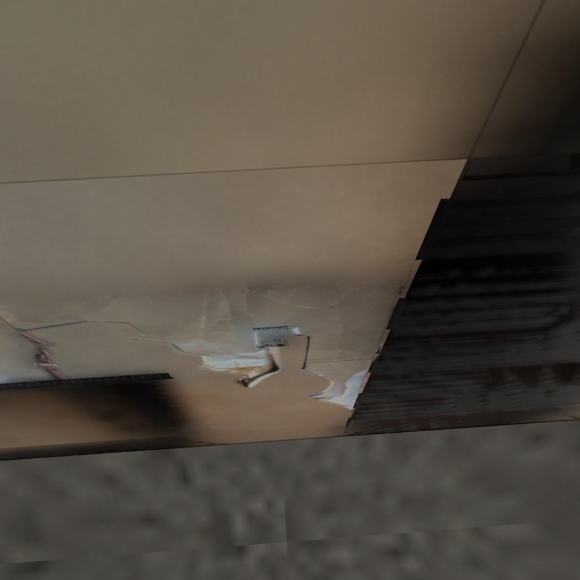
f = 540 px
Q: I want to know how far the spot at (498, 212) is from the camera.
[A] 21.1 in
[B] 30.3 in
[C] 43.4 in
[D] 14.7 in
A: B
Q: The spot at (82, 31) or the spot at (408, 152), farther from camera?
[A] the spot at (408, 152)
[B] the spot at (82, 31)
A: A
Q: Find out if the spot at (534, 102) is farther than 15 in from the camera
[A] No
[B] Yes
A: B
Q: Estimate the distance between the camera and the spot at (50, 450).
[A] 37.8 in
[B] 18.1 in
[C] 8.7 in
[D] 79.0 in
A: D
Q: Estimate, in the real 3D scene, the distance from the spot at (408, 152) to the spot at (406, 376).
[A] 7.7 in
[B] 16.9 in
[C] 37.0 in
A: C
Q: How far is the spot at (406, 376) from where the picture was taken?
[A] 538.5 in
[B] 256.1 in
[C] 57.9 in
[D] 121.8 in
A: C
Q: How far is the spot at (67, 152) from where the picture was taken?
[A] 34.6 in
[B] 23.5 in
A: B
